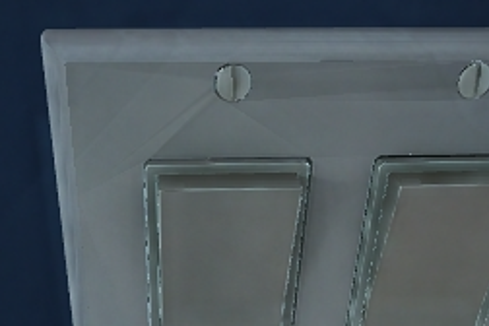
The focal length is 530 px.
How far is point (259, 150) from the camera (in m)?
0.103
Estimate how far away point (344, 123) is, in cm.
10.2
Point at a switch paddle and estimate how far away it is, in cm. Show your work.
Location: (206, 268)
Opposite edges: (161, 291), (286, 288)
Apparent span = √((286 − 161)² + (291 − 288)²) = 125 px
True span ≈ 2.7 cm
Distance from the camera = focal length × true span / apparent span = 530 × 2.7 / 125 = 11.4 cm
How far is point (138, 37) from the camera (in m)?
0.095
